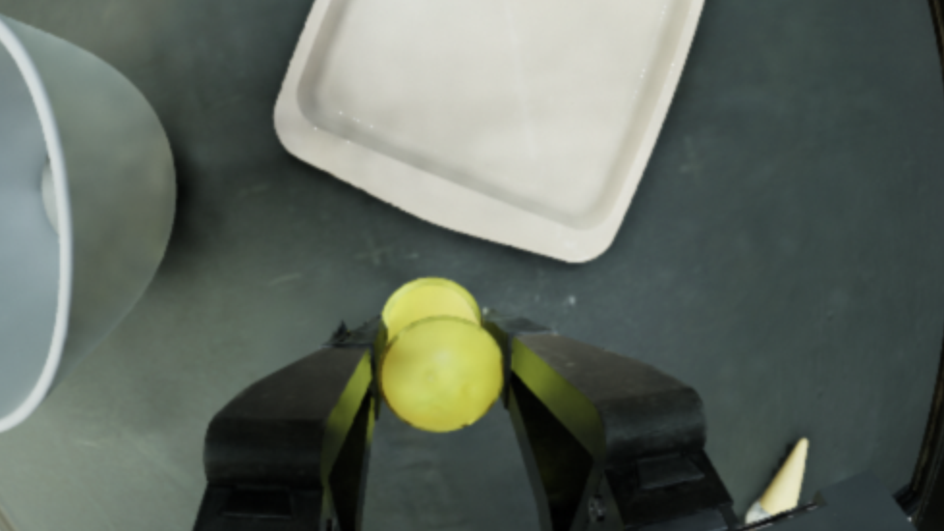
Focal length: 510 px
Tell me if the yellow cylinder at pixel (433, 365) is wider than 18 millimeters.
Yes.

